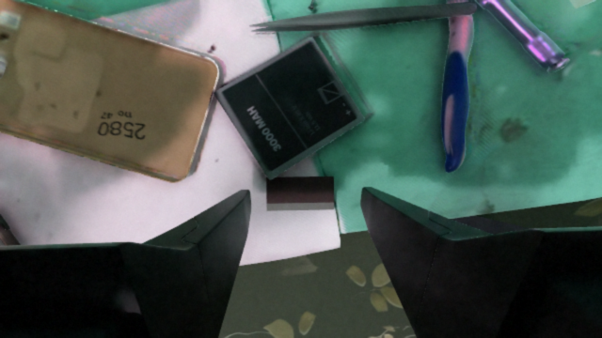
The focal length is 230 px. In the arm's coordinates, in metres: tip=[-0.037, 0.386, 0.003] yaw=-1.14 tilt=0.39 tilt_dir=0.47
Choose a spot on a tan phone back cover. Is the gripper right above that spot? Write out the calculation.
Tan phone back cover: pixel (43, 81)
Spot straight below the gripper: (303, 192)
Offset right in the picture ≈ -0.160 m
Offset up in the picture ≈ 0.073 m
Picture right, in the arm's axes = (cos(yaw), sin(yaw)) = (cos(-1.14), sin(-1.14)) = (0.418, -0.909)
Picture up, in the arm's axes = (-sin(yaw), cos(yaw)) = (0.909, 0.418)
Move = offset right × picture right + offset up × picture up = -0.160 × (0.418, -0.909) + 0.073 × (0.909, 0.418) = (-0.001, 0.176) m
Target = tip + move = (-0.037, 0.386) + (-0.001, 0.176) = (-0.038, 0.562) m
Distance to move = √((-0.001)² + 0.176²) = 0.176 m
Lined up (within 0.02 m)? 0.176 ≥ 0.02, so no
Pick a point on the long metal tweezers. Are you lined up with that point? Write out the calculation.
Long metal tweezers: pixel (289, 24)
Spot straight below the gripper: (303, 192)
Offset right in the picture ≈ -0.007 m
Offset up in the picture ≈ 0.104 m
Picture right, in the arm's axes = (cos(yaw), sin(yaw)) = (cos(-1.14), sin(-1.14)) = (0.418, -0.909)
Picture up, in the arm's axes = (-sin(yaw), cos(yaw)) = (0.909, 0.418)
Move = offset right × picture right + offset up × picture up = -0.007 × (0.418, -0.909) + 0.104 × (0.909, 0.418) = (0.092, 0.050) m
Target = tip + move = (-0.037, 0.386) + (0.092, 0.050) = (0.055, 0.436) m
Distance to move = √(0.092² + 0.050²) = 0.105 m
Lined up (within 0.02 m)? 0.105 ≥ 0.02, so no
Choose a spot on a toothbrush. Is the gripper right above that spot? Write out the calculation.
Toothbrush: pixel (459, 92)
Spot straight below the gripper: (303, 192)
Offset right in the picture ≈ 0.099 m
Offset up in the picture ≈ 0.061 m
Picture right, in the arm's axes = (cos(yaw), sin(yaw)) = (cos(-1.14), sin(-1.14)) = (0.418, -0.909)
Picture up, in the arm's axes = (-sin(yaw), cos(yaw)) = (0.909, 0.418)
Move = offset right × picture right + offset up × picture up = 0.099 × (0.418, -0.909) + 0.061 × (0.909, 0.418) = (0.097, -0.064) m
Target = tip + move = (-0.037, 0.386) + (0.097, -0.064) = (0.060, 0.322) m
Distance to move = √(0.097² + (-0.064)²) = 0.116 m
Lined up (within 0.02 m)? 0.116 ≥ 0.02, so no
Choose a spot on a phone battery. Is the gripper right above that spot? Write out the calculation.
Phone battery: pixel (297, 110)
Spot straight below the gripper: (303, 192)
Offset right in the picture ≈ -0.003 m
Offset up in the picture ≈ 0.052 m
Picture right, in the arm's axes = (cos(yaw), sin(yaw)) = (cos(-1.14), sin(-1.14)) = (0.418, -0.909)
Picture up, in the arm's axes = (-sin(yaw), cos(yaw)) = (0.909, 0.418)
Move = offset right × picture right + offset up × picture up = -0.003 × (0.418, -0.909) + 0.052 × (0.909, 0.418) = (0.046, 0.024) m
Target = tip + move = (-0.037, 0.386) + (0.046, 0.024) = (0.009, 0.410) m
Distance to move = √(0.046² + 0.024²) = 0.052 m
Lined up (within 0.02 m)? 0.052 ≥ 0.02, so no
